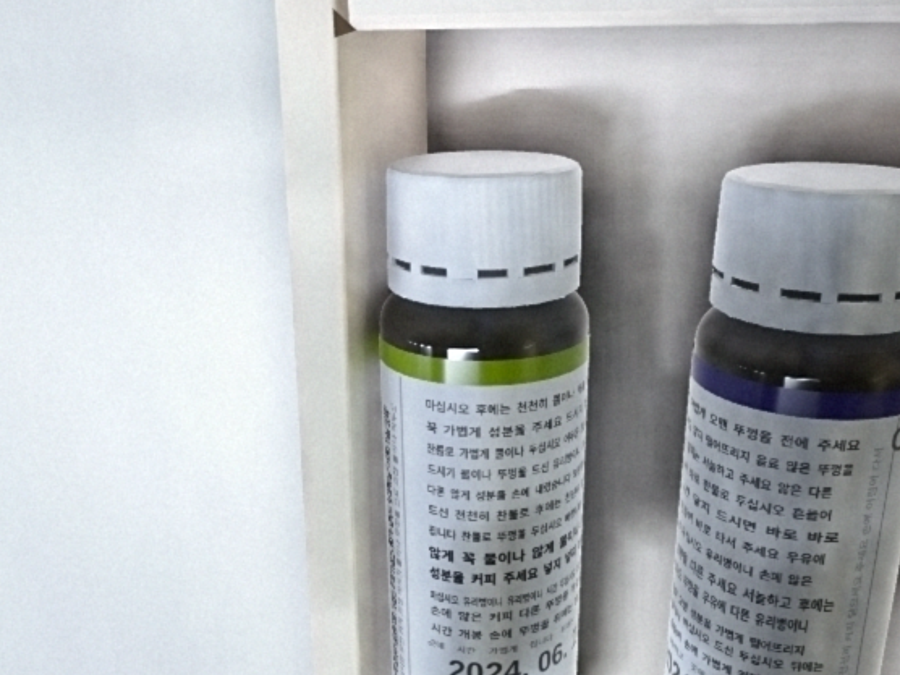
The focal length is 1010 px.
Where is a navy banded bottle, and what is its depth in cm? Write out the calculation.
Location: (753, 557)
Edges: (673, 576), (893, 595)
Size in the image = √((893 - 673)² + (595 - 576)²) = 221 px
Actual size ≈ 2.3 cm
Distance = focal length × actual size / size in the image = 1010 × 2.3 / 221 = 10.5 cm
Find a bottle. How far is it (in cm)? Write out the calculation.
Location: (523, 475)
Edges: (386, 547), (580, 545)
Size in the image = √((580 - 386)² + (547 - 545)²) = 194 px
Actual size ≈ 2.3 cm
Distance = focal length × actual size / size in the image = 1010 × 2.3 / 194 = 12.0 cm
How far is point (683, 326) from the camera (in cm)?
12.3
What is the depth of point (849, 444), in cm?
9.8
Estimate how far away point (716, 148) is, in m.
0.115
